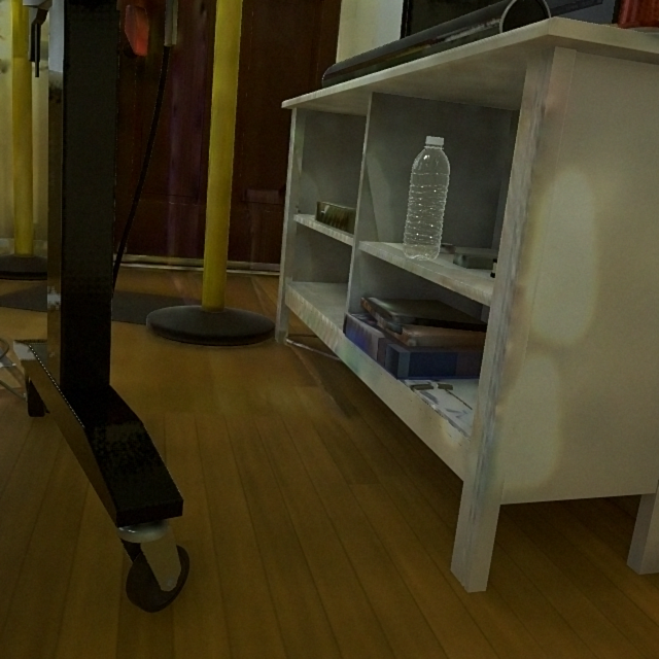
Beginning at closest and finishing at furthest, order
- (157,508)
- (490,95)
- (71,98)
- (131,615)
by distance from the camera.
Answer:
(157,508)
(131,615)
(71,98)
(490,95)

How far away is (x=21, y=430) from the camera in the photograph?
1.154 m

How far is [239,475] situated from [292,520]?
0.156 m

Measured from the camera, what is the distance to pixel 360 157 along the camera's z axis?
1849 mm

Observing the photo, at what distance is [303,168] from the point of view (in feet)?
5.940

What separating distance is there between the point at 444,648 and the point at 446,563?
6.60 inches

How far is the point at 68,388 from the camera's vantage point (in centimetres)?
87.3

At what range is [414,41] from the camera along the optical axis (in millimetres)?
1127

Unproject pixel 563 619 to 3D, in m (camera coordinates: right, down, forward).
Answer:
(0.281, 0.347, 0.801)

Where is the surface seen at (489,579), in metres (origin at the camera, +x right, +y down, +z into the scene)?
(0.208, 0.324, 0.866)

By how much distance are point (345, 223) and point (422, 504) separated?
642mm

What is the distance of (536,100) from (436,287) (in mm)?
676

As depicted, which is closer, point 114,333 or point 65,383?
point 65,383

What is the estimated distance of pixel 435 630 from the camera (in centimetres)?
75.6

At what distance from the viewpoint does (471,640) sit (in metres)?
0.746

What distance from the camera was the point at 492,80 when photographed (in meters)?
0.987

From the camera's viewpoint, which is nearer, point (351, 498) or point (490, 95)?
point (351, 498)

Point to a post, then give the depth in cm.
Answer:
[211,325], 182.0 cm

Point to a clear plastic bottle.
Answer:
[434,165]
